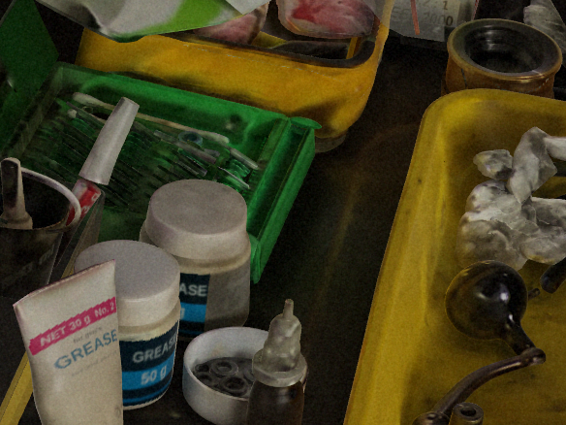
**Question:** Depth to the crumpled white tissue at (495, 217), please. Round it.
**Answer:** The camera is 1.4 m from the crumpled white tissue at (495, 217).

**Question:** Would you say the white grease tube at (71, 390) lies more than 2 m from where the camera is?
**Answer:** No.

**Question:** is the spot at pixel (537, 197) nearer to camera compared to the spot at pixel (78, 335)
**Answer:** No.

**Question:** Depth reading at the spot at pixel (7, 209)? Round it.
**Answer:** The spot at pixel (7, 209) sits about 1.3 m away.

